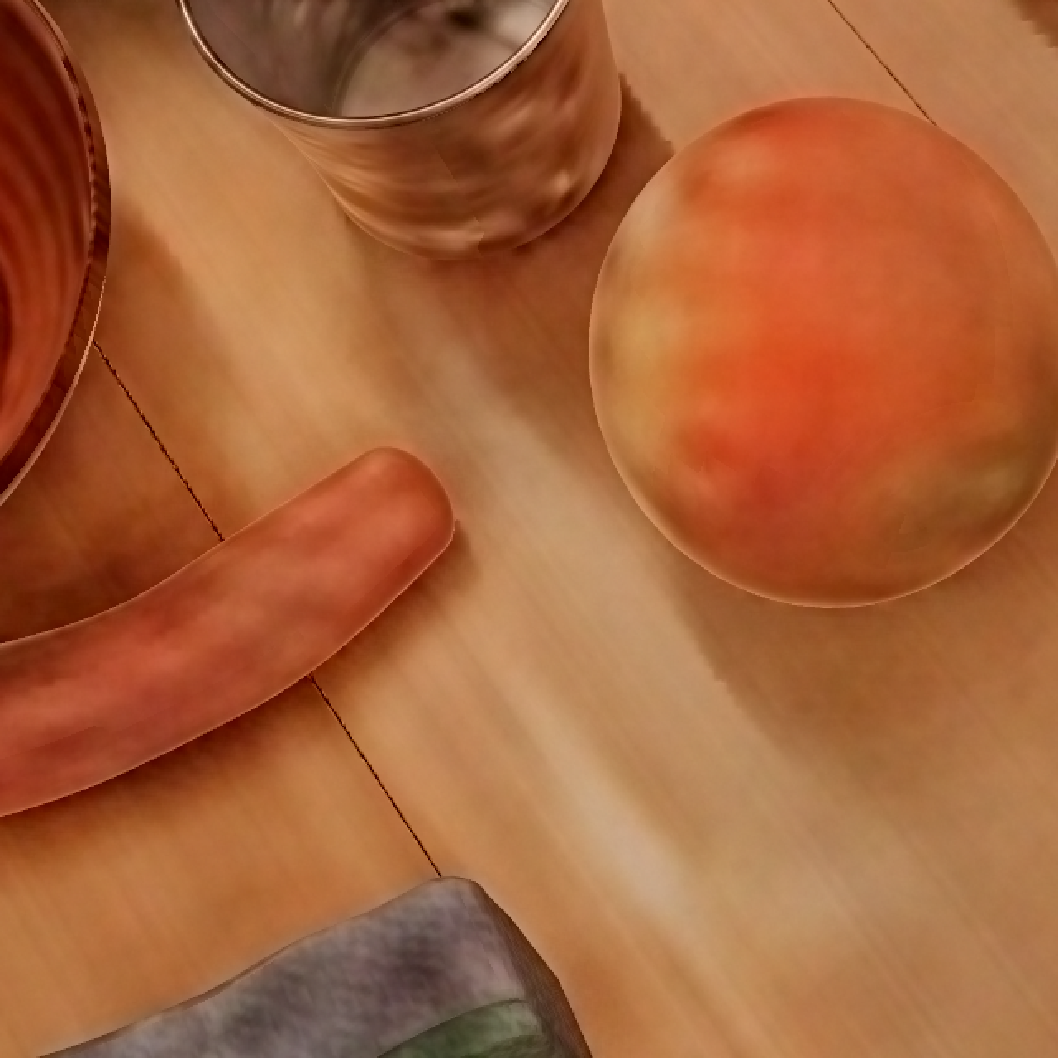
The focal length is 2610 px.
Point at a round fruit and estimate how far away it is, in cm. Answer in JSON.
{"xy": [804, 295], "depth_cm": 40.0}
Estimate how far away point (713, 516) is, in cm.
41.6
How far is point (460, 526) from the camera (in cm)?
48.9
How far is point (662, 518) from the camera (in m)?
0.430
